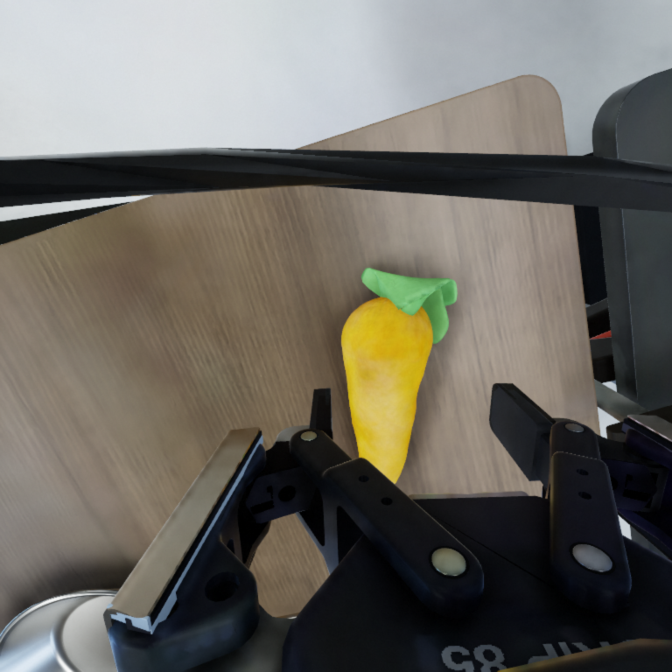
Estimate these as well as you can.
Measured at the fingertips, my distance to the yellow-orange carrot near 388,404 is 1.3 cm.
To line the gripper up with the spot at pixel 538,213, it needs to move 7.0 cm to the right.
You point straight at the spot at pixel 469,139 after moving 3.2 cm to the right and 11.0 cm up.
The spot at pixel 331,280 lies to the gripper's left.
